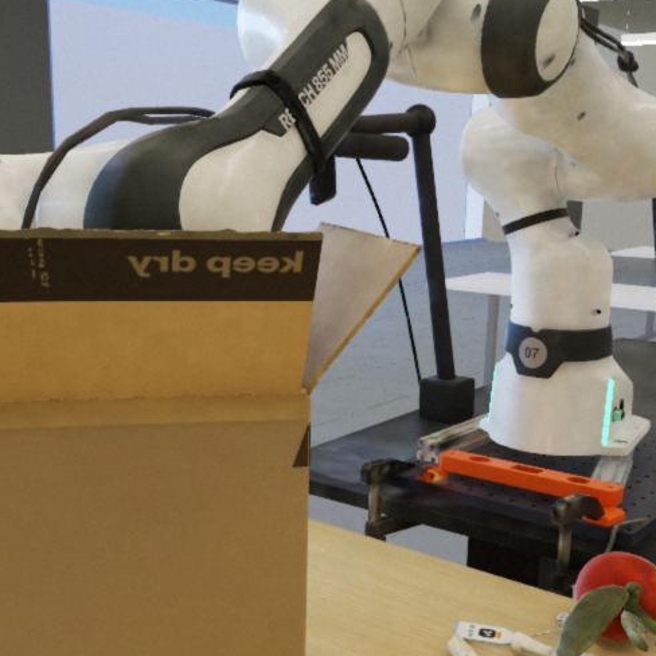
- more distant: the brown cardboard box located at (12, 520) or the spirit level located at (476, 465): spirit level
- which farther the spot at (389, 649) or the spot at (655, 429): spot at (655, 429)
- estimated depth of the spot at (84, 487) (centimeters): 49.8
- distance camera to the spot at (250, 182) (centimeters): 51.5
- the spot at (589, 252) depth (from camera) (centimeters): 108.5
- est. distance the spot at (315, 469) to the spot at (389, 649) (centimeters): 39.9
- the spot at (315, 469) camera range (centimeters): 116.6
- the spot at (157, 315) camera depth (centimeters): 46.6
